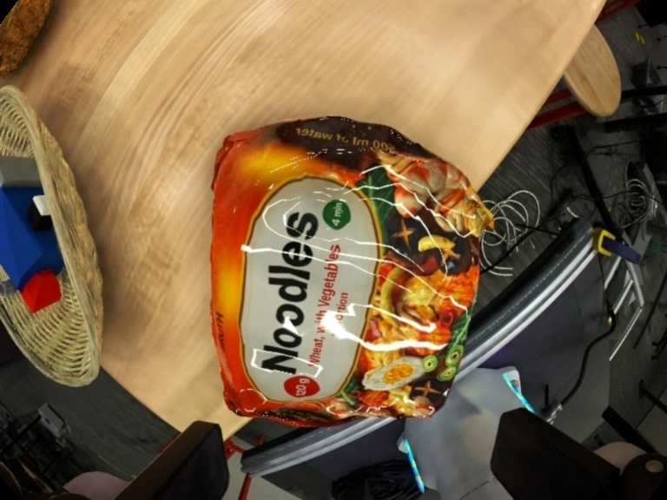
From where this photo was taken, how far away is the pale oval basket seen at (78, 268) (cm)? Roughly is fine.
About 10 centimetres.
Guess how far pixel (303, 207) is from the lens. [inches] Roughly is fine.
About 4 inches.
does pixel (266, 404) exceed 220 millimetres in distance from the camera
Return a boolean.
False
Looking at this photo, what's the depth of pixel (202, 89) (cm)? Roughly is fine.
About 13 centimetres.
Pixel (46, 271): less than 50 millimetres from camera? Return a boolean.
False
